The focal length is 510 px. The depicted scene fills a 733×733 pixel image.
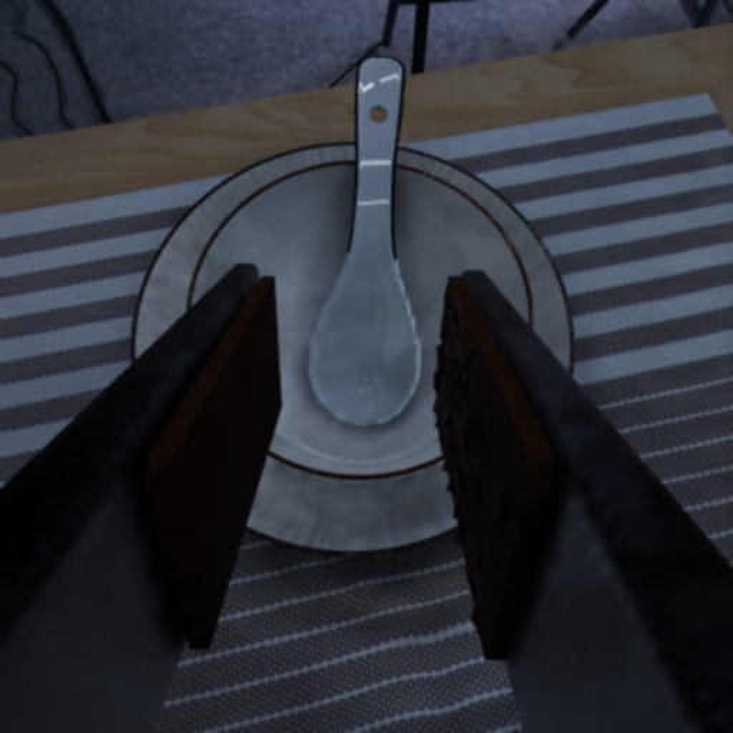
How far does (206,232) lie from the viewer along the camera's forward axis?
9.26 inches

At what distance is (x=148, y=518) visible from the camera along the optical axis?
42 millimetres

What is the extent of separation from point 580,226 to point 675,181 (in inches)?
2.42

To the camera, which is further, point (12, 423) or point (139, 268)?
point (139, 268)

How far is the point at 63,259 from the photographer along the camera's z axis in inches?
10.12

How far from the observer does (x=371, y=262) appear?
0.644 feet

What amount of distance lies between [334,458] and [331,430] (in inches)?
0.87

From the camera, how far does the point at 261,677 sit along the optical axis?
0.662ft

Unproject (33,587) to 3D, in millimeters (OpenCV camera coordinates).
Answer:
(-18, 12, 28)

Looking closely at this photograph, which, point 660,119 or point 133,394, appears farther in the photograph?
point 660,119

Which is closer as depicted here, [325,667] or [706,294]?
[325,667]

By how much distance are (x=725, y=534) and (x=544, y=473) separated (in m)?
0.236

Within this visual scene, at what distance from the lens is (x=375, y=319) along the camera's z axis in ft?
0.683

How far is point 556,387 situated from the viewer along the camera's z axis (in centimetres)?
4.8

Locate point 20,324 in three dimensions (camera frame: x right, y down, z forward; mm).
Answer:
(-166, -20, 246)

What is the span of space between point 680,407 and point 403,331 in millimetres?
138

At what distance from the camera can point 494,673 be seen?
20.3cm
